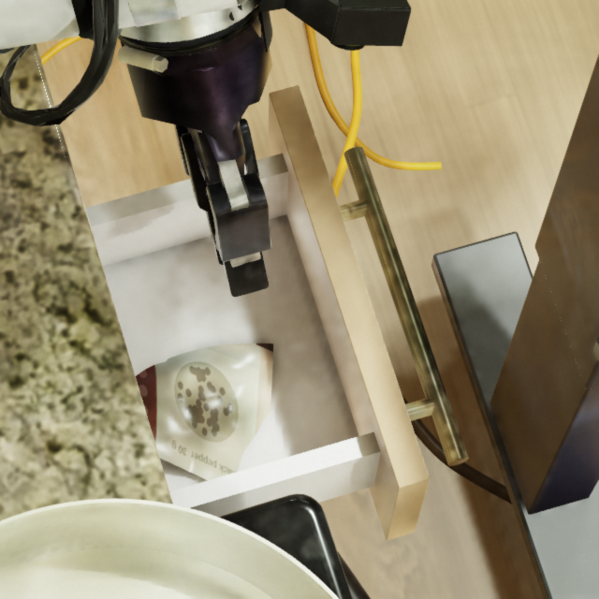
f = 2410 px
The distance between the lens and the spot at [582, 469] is 1.9m.
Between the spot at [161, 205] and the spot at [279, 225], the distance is 0.1m.
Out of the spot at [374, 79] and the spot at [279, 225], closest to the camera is the spot at [279, 225].
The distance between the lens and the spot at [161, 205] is 1.4m.
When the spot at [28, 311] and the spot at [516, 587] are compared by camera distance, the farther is the spot at [516, 587].
